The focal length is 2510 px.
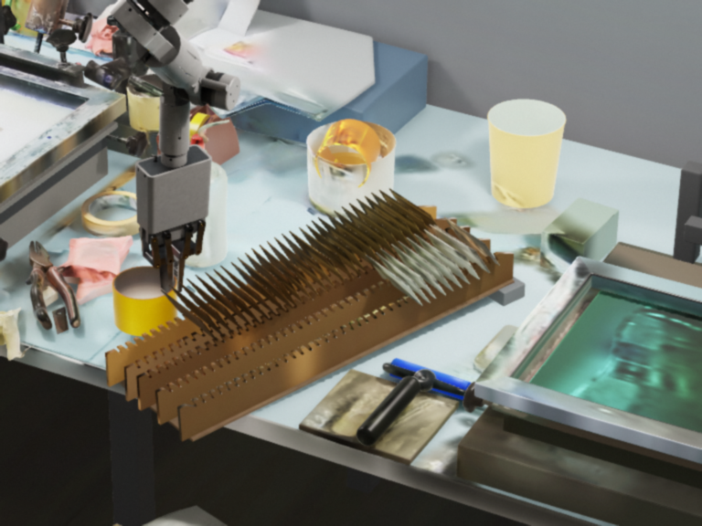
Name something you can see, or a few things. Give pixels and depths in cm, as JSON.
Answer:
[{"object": "pliers", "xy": [67, 291], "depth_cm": 351.3}, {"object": "pale yellow container", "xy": [518, 152], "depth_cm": 371.8}]

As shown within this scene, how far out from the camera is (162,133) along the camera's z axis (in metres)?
3.291

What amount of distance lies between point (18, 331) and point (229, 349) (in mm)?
302

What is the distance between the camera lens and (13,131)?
375.2 centimetres

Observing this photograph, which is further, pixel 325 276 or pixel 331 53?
pixel 331 53

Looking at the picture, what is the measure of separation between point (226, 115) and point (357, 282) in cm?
44.9

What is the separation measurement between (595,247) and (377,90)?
480 mm

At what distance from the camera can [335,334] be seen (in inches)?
132.21

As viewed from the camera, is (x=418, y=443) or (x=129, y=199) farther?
(x=129, y=199)

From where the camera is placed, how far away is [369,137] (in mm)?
3718

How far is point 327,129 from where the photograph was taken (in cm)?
379.6

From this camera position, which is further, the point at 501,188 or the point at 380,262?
the point at 501,188

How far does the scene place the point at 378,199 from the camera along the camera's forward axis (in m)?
3.545

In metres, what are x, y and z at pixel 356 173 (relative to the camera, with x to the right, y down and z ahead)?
(0.009, -0.133, 3.699)

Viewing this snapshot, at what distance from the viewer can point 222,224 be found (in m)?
3.596

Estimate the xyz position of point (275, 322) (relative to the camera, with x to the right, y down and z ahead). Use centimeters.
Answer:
(-10.2, 8.1, 340.9)

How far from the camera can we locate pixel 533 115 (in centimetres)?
380.4

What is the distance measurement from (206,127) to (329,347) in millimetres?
389
